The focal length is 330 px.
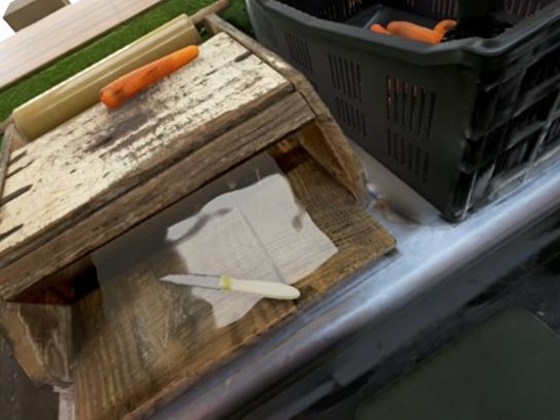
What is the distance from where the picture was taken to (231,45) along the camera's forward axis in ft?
1.758

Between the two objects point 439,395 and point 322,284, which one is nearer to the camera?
point 322,284

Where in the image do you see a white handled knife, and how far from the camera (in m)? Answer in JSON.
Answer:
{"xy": [201, 281], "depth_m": 0.467}

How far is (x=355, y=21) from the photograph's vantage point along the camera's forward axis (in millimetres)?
805

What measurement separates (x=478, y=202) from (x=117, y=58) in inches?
26.83

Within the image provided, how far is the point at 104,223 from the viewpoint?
39.7 cm

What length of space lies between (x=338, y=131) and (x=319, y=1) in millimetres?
490

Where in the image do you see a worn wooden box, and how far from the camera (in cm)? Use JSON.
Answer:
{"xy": [91, 166], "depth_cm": 44.3}

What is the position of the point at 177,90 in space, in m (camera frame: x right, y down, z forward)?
(-0.175, -0.201, 0.499)

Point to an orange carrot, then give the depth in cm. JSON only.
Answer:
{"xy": [183, 57], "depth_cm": 52.4}

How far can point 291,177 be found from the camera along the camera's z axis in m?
0.536

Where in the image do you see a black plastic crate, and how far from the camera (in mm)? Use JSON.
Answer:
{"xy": [471, 153], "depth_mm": 379}

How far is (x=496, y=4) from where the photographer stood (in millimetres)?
384

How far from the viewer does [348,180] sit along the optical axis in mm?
474

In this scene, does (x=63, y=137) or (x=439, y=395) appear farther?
(x=439, y=395)

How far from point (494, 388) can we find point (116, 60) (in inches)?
46.01

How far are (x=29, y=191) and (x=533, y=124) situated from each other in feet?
2.180

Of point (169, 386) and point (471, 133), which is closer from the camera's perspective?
point (471, 133)

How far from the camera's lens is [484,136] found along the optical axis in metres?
0.348

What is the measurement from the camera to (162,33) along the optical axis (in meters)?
0.621

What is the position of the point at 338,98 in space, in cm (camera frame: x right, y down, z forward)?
(8.8, -19.8, 55.4)
